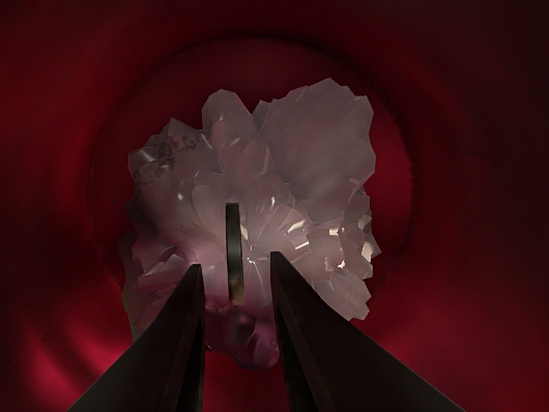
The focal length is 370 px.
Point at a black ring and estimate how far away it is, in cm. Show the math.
Location: (235, 216)
Edge pixels: (231, 203), (237, 304)
Span in the image = sqrt((237 - 231)^2 + (304 - 203)^2) = 101 px
Actual span ≈ 3.3 cm
Depth = focal length * actual span / span in the image = 370 * 3.3 / 101 = 12.1 cm
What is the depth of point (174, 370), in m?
0.07
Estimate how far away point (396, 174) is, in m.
0.18
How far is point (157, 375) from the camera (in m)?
0.06
